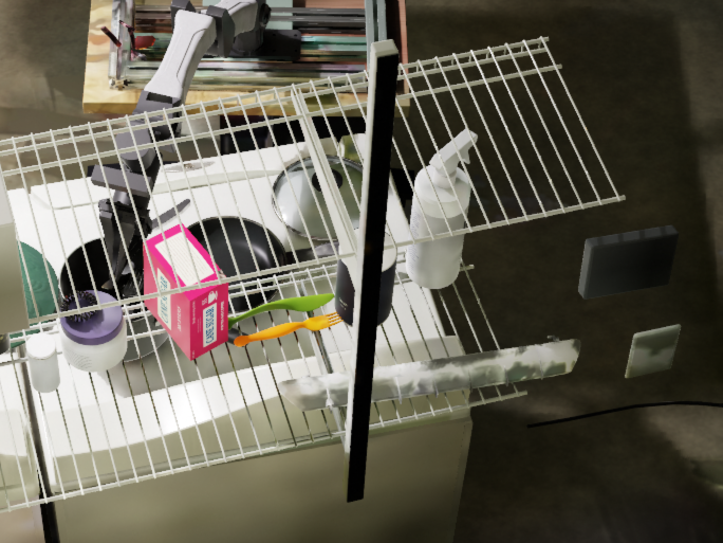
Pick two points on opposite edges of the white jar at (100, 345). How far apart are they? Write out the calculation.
Physical span ≈ 9.1 cm
Endpoints: (62, 350), (126, 343)
Span in pixels = √((126 - 62)² + (350 - 343)²) = 64 px
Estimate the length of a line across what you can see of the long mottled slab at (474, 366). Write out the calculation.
Physical span ≈ 4.9 cm
Endpoints: (472, 353), (478, 387)
Span in pixels = √((478 - 472)² + (387 - 353)²) = 35 px
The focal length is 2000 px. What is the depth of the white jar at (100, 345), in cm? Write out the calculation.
Distance = focal length × physical span / span in pixels = 2000 × 9.1 / 64 = 284.4 cm
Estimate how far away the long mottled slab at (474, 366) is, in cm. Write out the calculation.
Distance = focal length × physical span / span in pixels = 2000 × 4.9 / 35 = 280.0 cm
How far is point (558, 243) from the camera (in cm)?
461.0
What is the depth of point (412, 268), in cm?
295.5
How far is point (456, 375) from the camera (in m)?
2.856
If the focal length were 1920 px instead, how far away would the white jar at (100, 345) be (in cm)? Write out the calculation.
Distance = focal length × physical span / span in pixels = 1920 × 9.1 / 64 = 273.0 cm
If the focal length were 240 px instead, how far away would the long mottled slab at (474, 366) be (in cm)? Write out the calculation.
Distance = focal length × physical span / span in pixels = 240 × 4.9 / 35 = 33.6 cm
